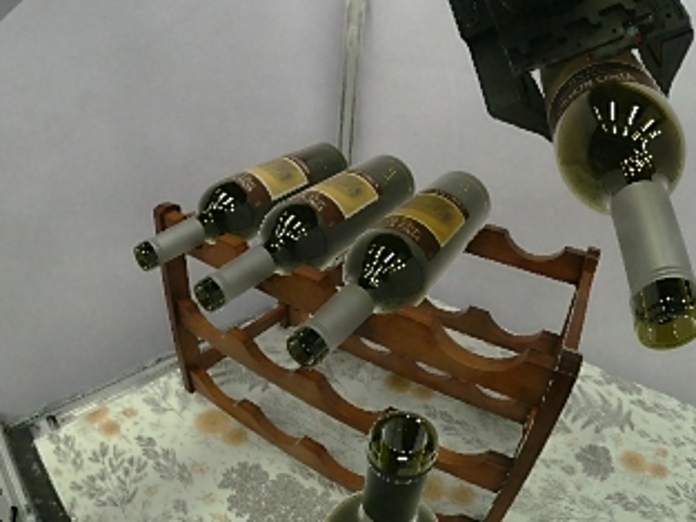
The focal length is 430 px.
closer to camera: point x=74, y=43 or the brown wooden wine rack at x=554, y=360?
The brown wooden wine rack at x=554, y=360.
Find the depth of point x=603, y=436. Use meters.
About 0.496 m.
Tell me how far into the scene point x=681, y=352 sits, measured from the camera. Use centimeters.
53.7 cm.
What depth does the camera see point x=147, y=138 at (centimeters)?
It's roughly 53.7 cm from the lens.
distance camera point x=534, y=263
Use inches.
Roughly 17.3 in from the viewpoint.
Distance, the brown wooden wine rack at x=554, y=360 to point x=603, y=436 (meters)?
Around 0.374 m.
